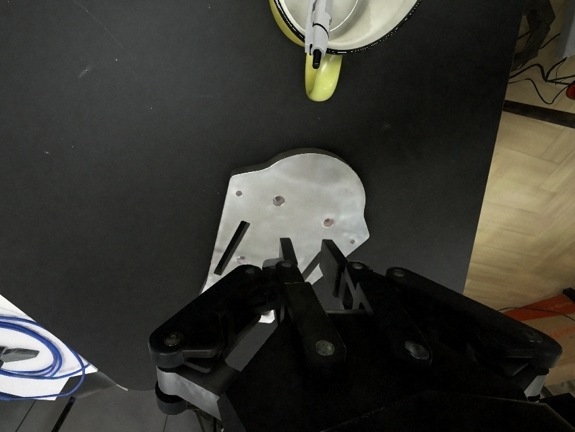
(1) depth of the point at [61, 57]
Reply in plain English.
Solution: Measured from the camera, the point at [61, 57] is 20.4 cm away.
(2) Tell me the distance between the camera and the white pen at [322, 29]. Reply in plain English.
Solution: The distance between the lens and the white pen at [322, 29] is 14.0 cm.
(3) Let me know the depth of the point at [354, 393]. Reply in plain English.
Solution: The range from the camera to the point at [354, 393] is 6.6 cm.
